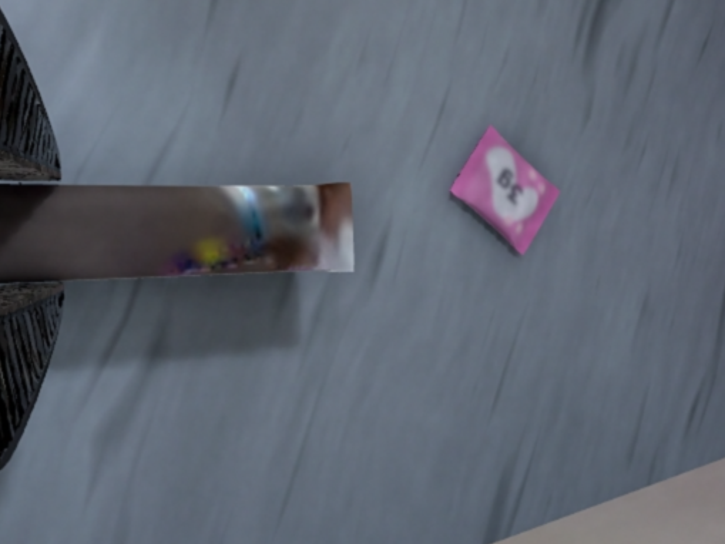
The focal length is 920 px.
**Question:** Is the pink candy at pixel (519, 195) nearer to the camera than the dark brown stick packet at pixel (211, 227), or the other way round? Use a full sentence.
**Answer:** For the dark brown stick packet at pixel (211, 227) versus the pink candy at pixel (519, 195), closer to the camera is the dark brown stick packet.

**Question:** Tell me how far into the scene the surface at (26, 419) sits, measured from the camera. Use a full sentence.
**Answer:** The range from the camera to the surface at (26, 419) is 16.7 cm.

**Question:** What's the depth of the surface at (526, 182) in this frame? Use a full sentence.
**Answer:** The surface at (526, 182) lies at roughly 29.2 cm from the camera.

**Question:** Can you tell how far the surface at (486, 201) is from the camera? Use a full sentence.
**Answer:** The surface at (486, 201) has a depth from the camera of 28.6 cm.

